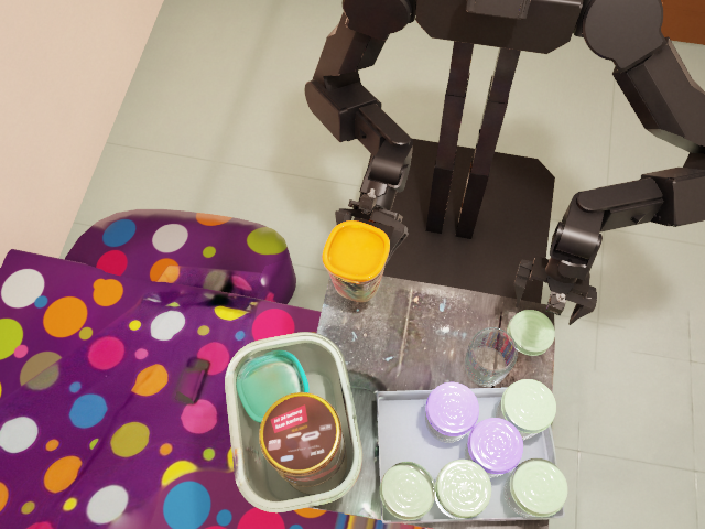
Input: Range to the floral box at 360,293?
Output: about 4.1 ft
Input: Would you say the green lid at 535,409 or the spot at 518,168 is farther from the camera?
Output: the spot at 518,168
Input: What's the range from the camera to the purple pillow at 133,234?
Output: about 6.6 ft
Input: Compare the spot at 443,10 with the jar at 489,364: which one is closer to the camera?
Output: the spot at 443,10
